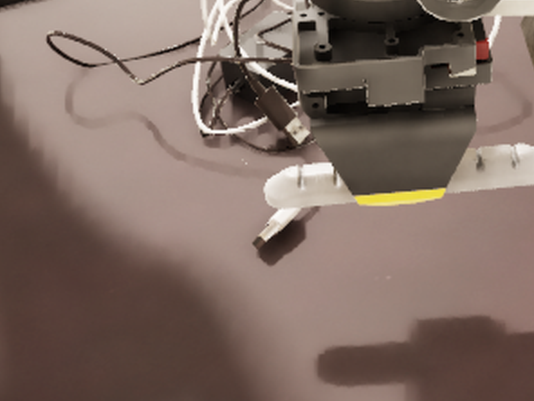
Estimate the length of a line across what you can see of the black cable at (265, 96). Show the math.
True span ≈ 5.3 cm
Edge pixels: (240, 67), (302, 139)
Apparent span = √((302 - 240)² + (139 - 67)²) = 95 px
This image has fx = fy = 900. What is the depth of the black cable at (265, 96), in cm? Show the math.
Distance from the camera = focal length · true span / apparent span = 900 · 5.3 / 95 = 50.2 cm
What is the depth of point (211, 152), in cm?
51.8
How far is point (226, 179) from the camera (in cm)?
50.1
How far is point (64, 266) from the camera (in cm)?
46.1
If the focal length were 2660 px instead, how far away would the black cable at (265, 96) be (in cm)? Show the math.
Distance from the camera = focal length · true span / apparent span = 2660 · 5.3 / 95 = 148.4 cm
